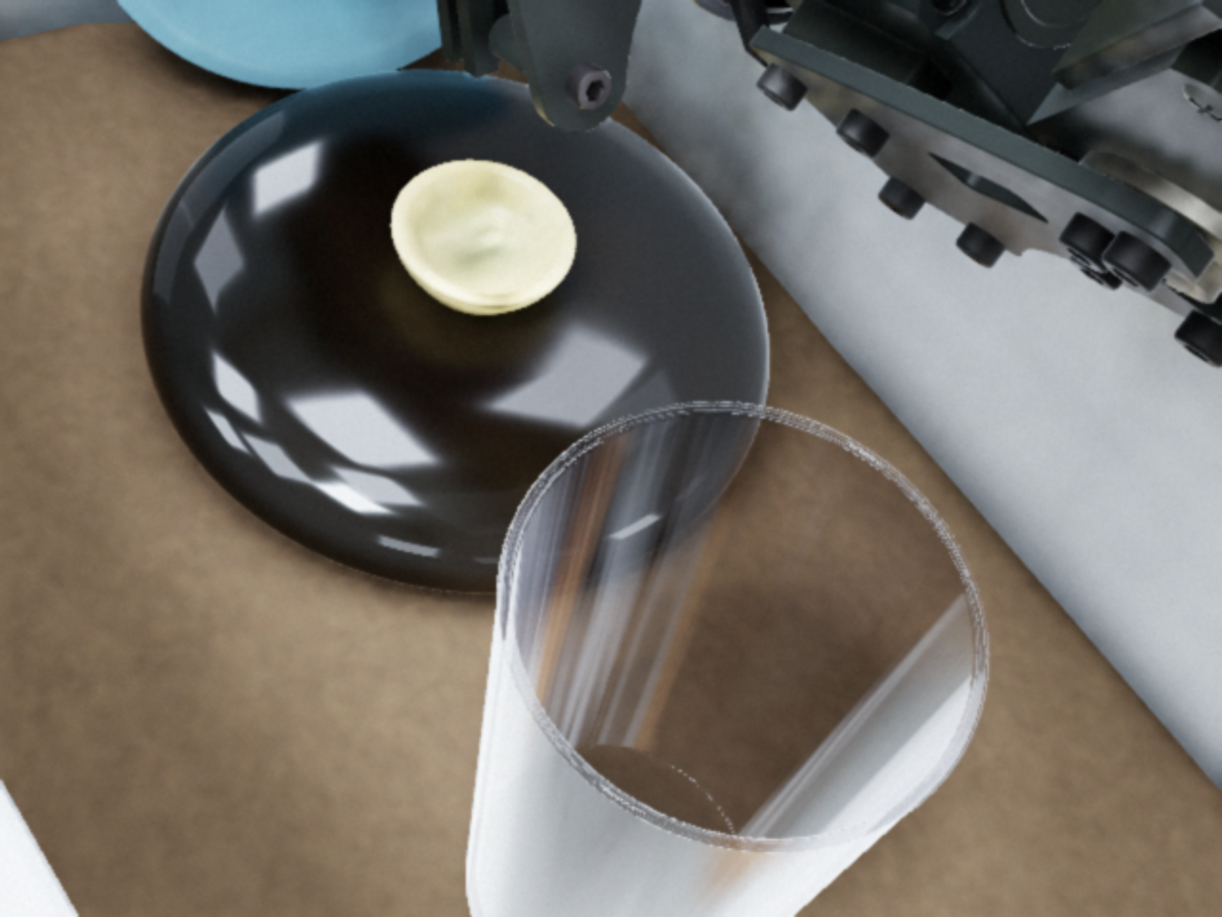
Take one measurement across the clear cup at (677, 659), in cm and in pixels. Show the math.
Physical size ~ 4.6 cm
Endpoints: (491, 659), (988, 659)
Size in pixels = 988 - 491 = 497 px
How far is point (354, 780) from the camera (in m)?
0.23
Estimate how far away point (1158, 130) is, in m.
0.12
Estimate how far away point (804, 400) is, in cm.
27.7
